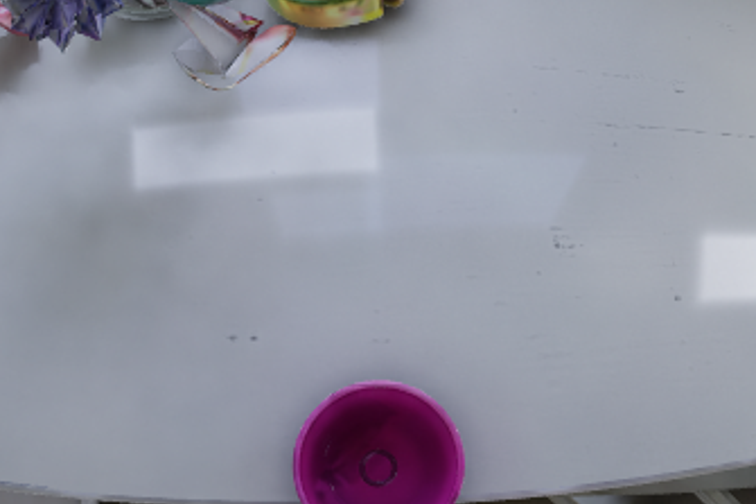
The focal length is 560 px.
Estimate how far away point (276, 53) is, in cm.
28.0
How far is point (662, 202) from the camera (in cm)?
25.3
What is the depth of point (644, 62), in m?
0.283
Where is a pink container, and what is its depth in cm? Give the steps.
Location: (378, 482)
Opposite edges: (293, 464), (464, 464)
Size in the image = 464 - 293 = 171 px
Actual size ≈ 5.8 cm
Depth = focal length * actual size / size in the image = 560 * 5.8 / 171 = 19.0 cm
